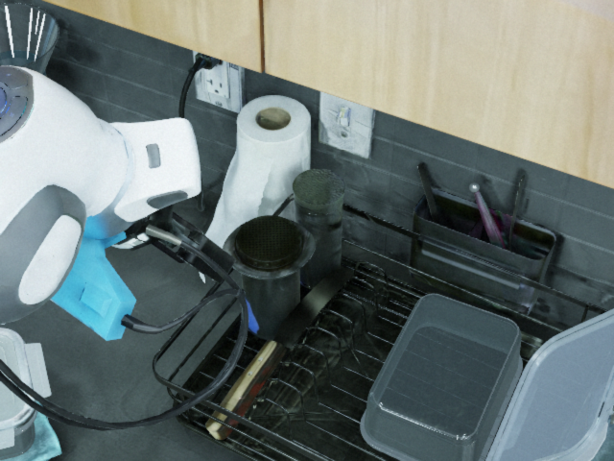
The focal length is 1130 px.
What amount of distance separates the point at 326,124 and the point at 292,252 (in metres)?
0.189

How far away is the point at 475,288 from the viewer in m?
1.263

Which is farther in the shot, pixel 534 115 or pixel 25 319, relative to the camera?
pixel 25 319

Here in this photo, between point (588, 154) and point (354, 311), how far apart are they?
1.944 feet

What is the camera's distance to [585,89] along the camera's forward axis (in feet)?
2.371

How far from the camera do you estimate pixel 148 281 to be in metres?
1.371

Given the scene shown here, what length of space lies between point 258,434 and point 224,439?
0.146 feet

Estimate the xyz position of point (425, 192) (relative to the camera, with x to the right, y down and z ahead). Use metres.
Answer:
(0.132, -0.042, 1.268)

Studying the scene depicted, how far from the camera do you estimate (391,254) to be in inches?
54.83

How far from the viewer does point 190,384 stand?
121.2cm

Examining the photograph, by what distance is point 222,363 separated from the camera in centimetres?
125.3

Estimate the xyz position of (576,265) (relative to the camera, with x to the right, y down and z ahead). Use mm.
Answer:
(298, 39, 1258)

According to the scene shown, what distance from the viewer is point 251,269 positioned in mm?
1167

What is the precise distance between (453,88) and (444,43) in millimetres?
36

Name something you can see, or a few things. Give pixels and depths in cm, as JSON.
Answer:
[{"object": "utensil", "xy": [293, 325], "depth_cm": 121.3}, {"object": "clear container", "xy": [453, 414], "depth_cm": 111.3}]

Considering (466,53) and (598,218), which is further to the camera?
(598,218)

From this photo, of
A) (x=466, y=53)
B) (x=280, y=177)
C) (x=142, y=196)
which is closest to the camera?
(x=466, y=53)

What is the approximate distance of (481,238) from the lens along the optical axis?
1288 millimetres
